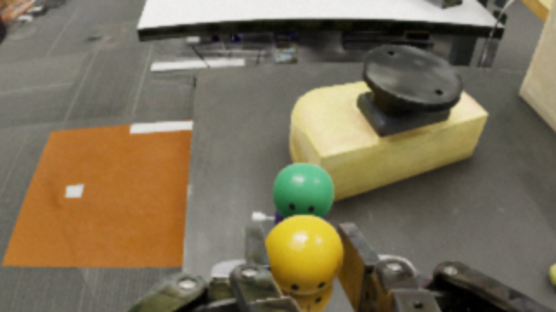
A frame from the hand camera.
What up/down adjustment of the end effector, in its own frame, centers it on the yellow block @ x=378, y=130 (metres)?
0.033 m up
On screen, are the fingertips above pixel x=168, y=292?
Yes
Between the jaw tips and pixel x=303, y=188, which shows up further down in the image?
The jaw tips
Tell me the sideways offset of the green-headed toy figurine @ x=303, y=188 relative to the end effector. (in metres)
0.011 m right
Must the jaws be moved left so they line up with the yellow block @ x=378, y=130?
No
